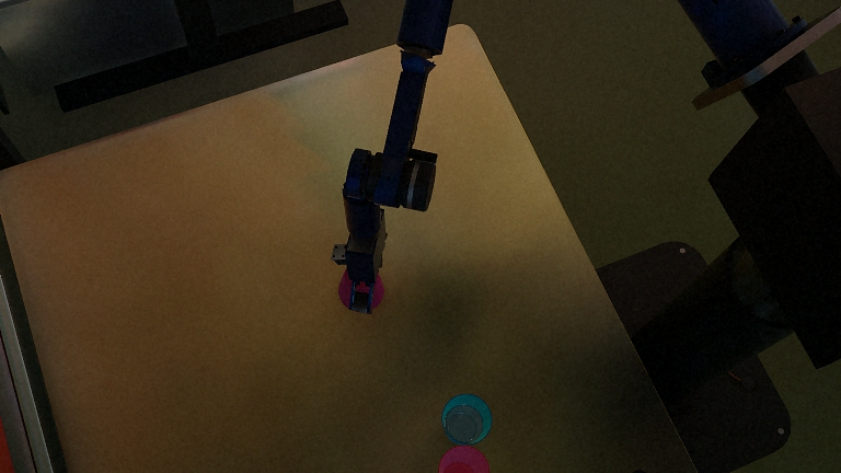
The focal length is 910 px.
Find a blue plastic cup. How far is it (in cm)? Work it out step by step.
Location: (473, 418)
Edge pixels: (441, 419), (491, 419)
Span in the image = 491 − 441 = 50 px
Physical span ≈ 7.9 cm
Depth = focal length × physical span / span in the image = 910 × 7.9 / 50 = 143.8 cm
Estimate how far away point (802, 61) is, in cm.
111.5
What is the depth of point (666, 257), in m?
1.975
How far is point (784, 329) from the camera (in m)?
1.300
